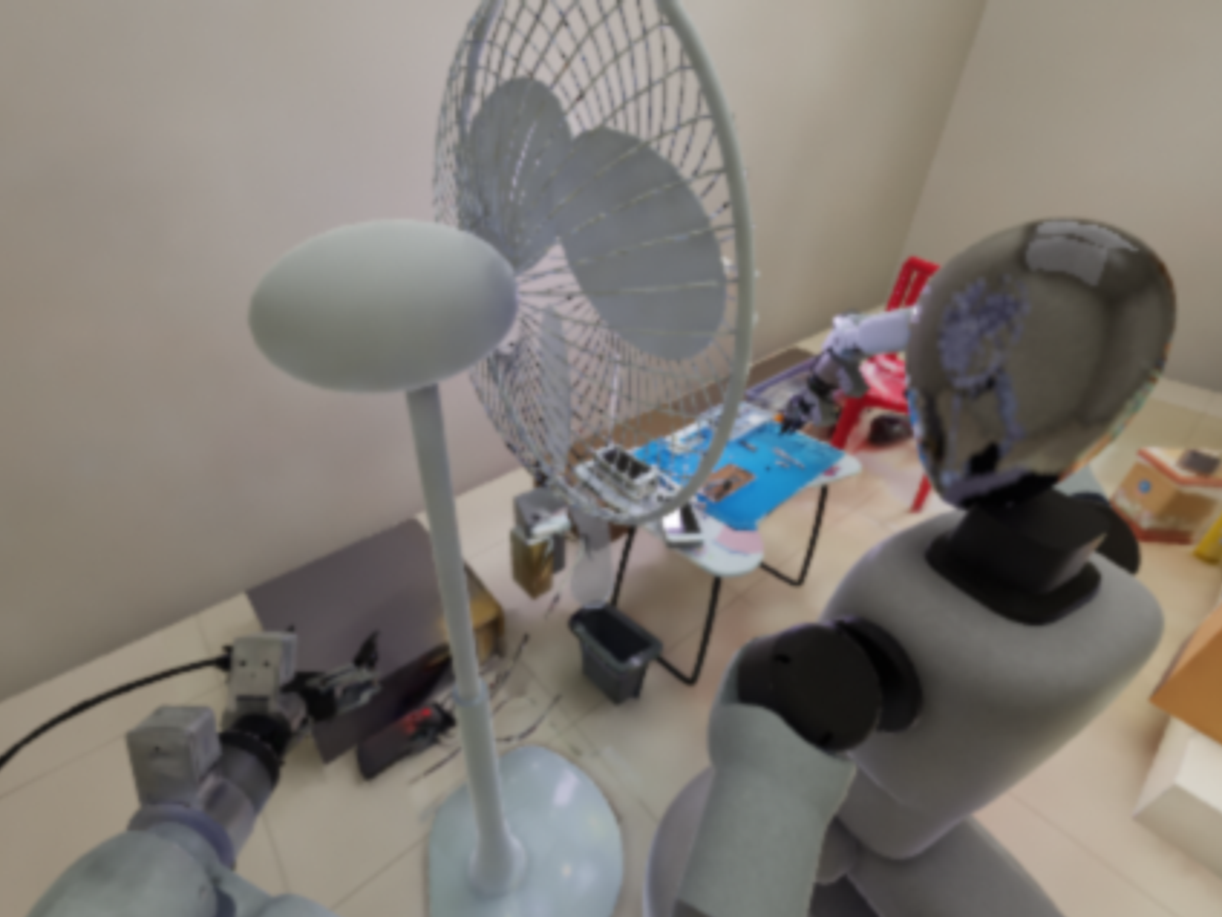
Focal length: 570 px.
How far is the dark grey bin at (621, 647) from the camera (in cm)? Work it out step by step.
True size ≈ 21.1 cm
Opposite edges: (575, 611), (642, 678)
Size in the image = √((642 - 575)² + (678 - 611)²) = 95 px
Depth = focal length × true size / size in the image = 570 × 21.1 / 95 = 126.6 cm
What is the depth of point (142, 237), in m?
1.117
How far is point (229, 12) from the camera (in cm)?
105.1
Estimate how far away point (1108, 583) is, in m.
0.507
